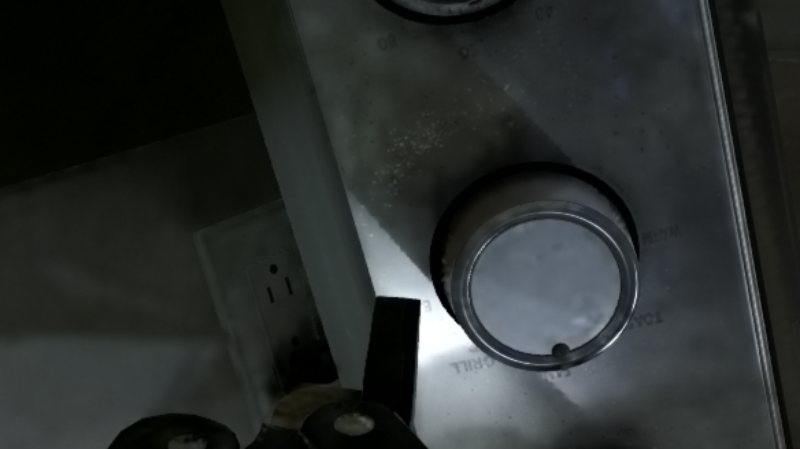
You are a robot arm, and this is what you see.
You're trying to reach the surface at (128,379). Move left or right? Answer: left
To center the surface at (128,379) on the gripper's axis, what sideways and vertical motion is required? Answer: left 6.3 in, then down 5.2 in
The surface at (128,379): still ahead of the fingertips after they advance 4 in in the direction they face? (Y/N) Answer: Y
